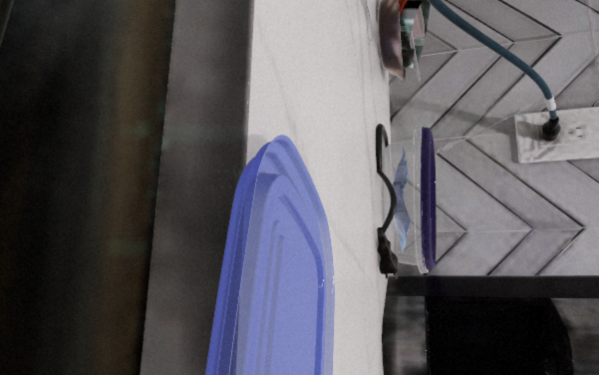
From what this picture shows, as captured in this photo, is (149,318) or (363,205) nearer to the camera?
(149,318)

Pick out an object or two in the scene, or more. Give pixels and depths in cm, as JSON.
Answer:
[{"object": "round container", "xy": [396, 61], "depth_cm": 67.7}, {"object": "wall outlet", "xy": [595, 130], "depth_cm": 74.7}, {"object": "black plug cord", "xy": [387, 255], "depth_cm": 52.2}, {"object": "purple lid", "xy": [430, 227], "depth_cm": 56.0}]

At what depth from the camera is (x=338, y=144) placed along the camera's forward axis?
1.065ft

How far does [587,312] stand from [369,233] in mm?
239

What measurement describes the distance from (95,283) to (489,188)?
0.69 metres

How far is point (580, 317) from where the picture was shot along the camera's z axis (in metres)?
0.51

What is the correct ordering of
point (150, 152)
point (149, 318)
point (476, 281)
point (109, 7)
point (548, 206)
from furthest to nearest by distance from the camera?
point (548, 206), point (476, 281), point (109, 7), point (150, 152), point (149, 318)

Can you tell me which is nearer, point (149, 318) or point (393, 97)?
point (149, 318)

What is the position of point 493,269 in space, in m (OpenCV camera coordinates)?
(0.273, 0.117, 0.727)

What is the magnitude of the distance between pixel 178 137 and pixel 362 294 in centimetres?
27.0

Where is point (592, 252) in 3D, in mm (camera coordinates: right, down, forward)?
(393, 89, 704)

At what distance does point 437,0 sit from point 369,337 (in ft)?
1.00

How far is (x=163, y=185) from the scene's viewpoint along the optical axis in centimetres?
15.9

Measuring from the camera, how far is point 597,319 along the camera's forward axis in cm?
49.9

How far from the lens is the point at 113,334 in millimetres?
170

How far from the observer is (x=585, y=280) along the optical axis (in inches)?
22.70

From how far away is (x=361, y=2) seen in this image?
50.1 cm

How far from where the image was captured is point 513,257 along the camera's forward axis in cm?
72.6
